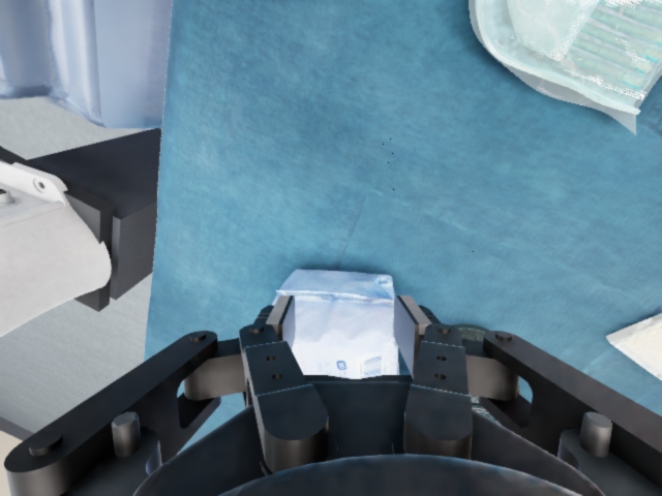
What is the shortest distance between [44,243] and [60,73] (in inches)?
7.11

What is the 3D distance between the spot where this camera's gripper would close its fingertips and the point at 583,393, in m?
0.10

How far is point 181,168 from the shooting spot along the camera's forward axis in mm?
321

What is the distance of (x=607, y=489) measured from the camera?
0.206 feet

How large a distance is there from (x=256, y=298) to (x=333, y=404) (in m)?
0.32

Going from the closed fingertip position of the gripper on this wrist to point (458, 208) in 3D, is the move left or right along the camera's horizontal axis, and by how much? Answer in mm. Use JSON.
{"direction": "right", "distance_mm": 99}

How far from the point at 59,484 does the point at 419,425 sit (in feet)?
0.22

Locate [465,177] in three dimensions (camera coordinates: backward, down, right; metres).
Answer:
(-0.258, -0.056, 0.106)

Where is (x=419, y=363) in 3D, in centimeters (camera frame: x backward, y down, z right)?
(-8.4, 3.0, 2.3)

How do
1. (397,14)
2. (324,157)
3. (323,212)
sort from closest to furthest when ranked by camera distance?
1. (397,14)
2. (324,157)
3. (323,212)

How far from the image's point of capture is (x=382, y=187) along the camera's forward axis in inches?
11.00

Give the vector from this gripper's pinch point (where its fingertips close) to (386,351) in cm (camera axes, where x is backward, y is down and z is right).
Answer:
(-8.3, 4.2, 3.4)

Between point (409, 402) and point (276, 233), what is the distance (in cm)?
27.7

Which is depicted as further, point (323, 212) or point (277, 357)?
point (323, 212)

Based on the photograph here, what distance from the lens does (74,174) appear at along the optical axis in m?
0.41

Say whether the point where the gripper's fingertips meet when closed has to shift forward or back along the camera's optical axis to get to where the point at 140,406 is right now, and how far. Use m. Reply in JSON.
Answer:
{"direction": "back", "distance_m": 0.079}

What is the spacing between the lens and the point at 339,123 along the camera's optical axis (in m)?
0.26

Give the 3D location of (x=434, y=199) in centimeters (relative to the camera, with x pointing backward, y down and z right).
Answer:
(-27.3, -4.0, 8.6)

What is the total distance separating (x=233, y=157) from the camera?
301 millimetres

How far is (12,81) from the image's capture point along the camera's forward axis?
31.5cm

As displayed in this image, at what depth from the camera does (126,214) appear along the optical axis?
38.9 centimetres

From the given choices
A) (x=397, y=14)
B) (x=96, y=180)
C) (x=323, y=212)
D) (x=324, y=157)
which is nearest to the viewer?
(x=397, y=14)

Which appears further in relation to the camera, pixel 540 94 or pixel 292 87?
pixel 292 87

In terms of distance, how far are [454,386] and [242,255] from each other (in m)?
0.31

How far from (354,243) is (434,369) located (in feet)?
0.77

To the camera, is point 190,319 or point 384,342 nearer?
point 384,342

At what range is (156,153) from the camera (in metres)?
0.52
